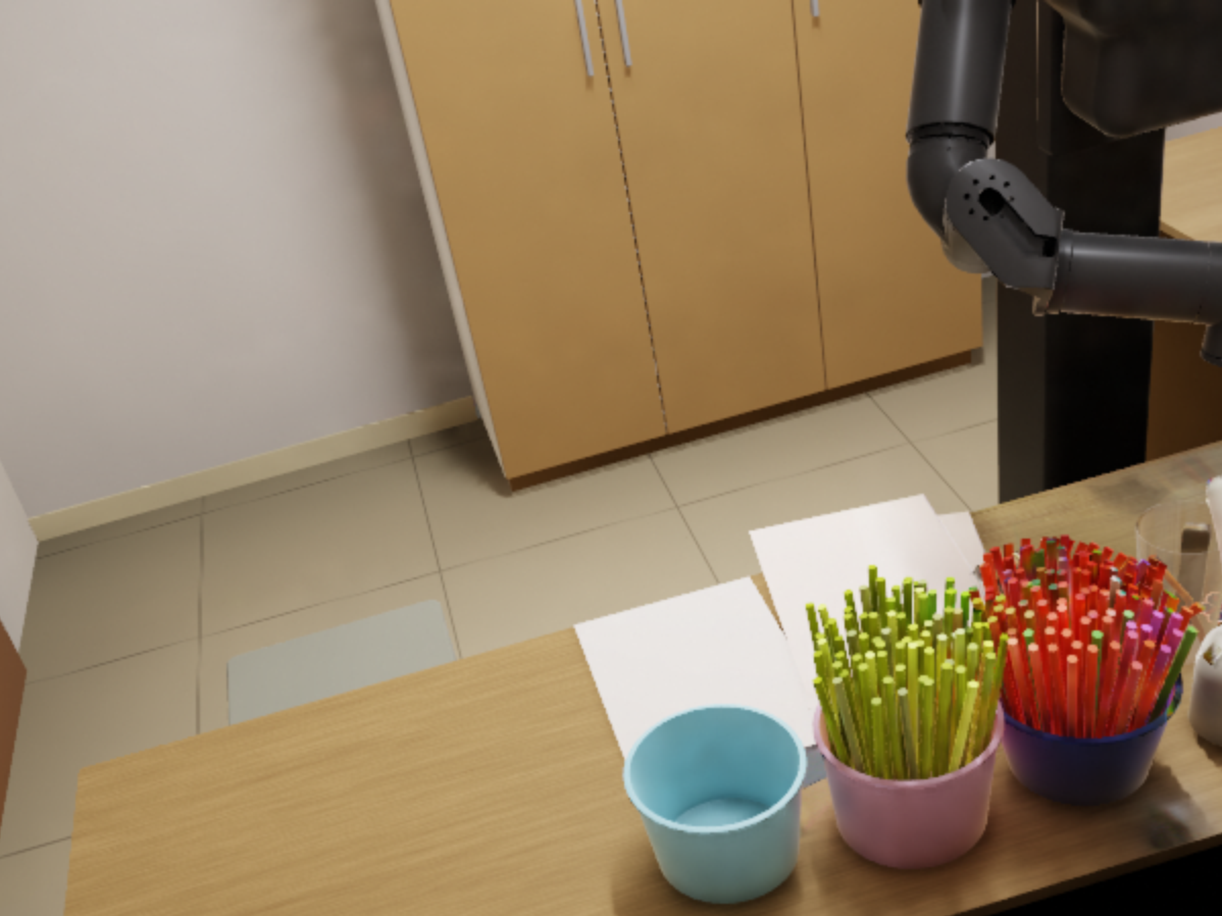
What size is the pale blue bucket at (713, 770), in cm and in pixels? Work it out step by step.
Actual size ≈ 17.9 cm
Edges: (715, 704), (715, 903)
Size in the image = 903 - 704 = 199 px
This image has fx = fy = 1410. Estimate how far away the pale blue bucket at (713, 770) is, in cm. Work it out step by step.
Distance = focal length × actual size / size in the image = 1410 × 17.9 / 199 = 126.8 cm
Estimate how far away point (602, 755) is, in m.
1.42
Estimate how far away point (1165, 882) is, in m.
1.25
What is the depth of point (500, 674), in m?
1.56
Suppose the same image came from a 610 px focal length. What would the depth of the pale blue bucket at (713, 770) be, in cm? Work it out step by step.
Distance = focal length × actual size / size in the image = 610 × 17.9 / 199 = 54.9 cm
